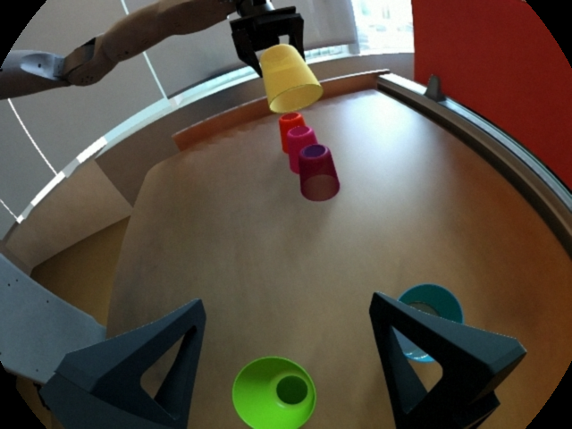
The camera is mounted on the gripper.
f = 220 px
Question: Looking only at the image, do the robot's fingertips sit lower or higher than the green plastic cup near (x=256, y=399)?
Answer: Higher.

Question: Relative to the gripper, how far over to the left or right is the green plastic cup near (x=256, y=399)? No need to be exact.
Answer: Left 3 cm.

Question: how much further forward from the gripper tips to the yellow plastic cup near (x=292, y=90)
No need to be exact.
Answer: 26 cm.

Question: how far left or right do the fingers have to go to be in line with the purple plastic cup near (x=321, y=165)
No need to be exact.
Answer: Right 6 cm.

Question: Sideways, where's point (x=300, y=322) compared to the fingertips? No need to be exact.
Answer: Right 2 cm.

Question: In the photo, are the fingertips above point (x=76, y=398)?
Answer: Yes.

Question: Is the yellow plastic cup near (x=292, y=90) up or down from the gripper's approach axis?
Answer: Up.

